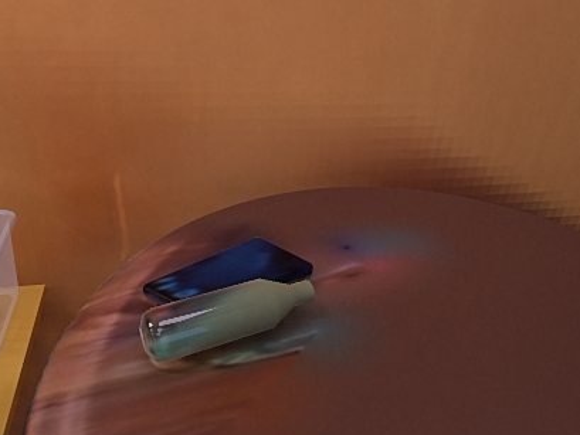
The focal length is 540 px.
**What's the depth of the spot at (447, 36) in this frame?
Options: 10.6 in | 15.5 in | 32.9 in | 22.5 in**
32.9 in

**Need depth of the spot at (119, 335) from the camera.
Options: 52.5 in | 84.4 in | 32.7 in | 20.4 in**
20.4 in

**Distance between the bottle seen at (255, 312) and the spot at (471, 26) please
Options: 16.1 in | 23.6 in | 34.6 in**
23.6 in

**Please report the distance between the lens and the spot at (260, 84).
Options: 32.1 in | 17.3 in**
32.1 in

